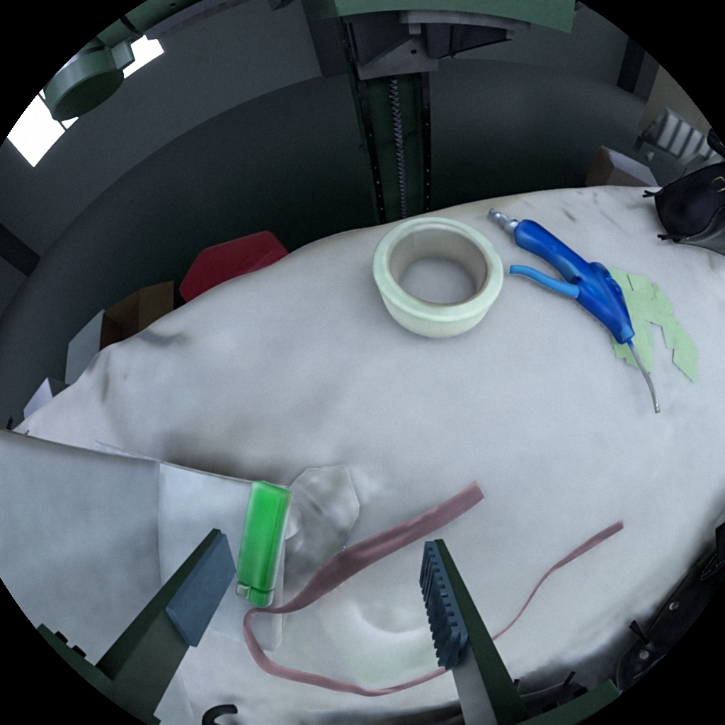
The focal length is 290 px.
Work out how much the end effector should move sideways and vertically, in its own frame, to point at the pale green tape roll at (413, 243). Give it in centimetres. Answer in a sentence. The sideways and vertical offset from the gripper's axis to the pale green tape roll at (413, 243) is 6.2cm to the right and 17.8cm up.
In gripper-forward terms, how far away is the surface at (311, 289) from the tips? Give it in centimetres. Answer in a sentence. Moving straight along its axis, the tool tip reaches the level of the surface at (311, 289) after 21.5cm.
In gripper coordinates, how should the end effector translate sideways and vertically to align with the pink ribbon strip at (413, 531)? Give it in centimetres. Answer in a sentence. To center the pink ribbon strip at (413, 531) on the tool axis, the gripper moves 5.2cm to the right and 4.8cm down.
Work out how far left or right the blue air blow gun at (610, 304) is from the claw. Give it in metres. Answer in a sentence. Seen from the wrist camera, the blue air blow gun at (610, 304) is offset from the fingertips by 0.268m to the right.
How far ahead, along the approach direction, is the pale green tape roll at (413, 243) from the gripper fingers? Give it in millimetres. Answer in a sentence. Depth-wise, along the approach, the pale green tape roll at (413, 243) lies in front of the fingers by 167mm.
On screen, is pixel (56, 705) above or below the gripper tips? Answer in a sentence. In the frame, pixel (56, 705) is below the gripper tips.
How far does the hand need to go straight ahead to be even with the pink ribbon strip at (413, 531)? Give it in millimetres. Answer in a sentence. Only counting the approach direction, the pink ribbon strip at (413, 531) is forward of the fingertip plane by 84mm.
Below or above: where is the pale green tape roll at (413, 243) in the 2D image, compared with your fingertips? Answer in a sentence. The pale green tape roll at (413, 243) appears above the fingertips in the 2D image.
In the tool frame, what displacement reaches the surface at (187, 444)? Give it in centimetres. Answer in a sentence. Measured from the fingertips in the gripper's own frame, the surface at (187, 444) lies 16.9cm to the left, 1.9cm down and 16.3cm forward.
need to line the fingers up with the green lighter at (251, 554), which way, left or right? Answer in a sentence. In this image, the green lighter at (251, 554) sits on the gripper's left.
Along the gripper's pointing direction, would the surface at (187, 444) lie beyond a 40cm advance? no
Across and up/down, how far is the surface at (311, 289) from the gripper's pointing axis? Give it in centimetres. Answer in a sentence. Aligning the claw with the surface at (311, 289) in gripper coordinates takes 3.9cm to the left and 14.3cm up.
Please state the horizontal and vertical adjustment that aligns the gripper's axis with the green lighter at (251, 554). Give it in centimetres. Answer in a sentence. The sideways and vertical offset from the gripper's axis to the green lighter at (251, 554) is 4.6cm to the left and 2.9cm down.
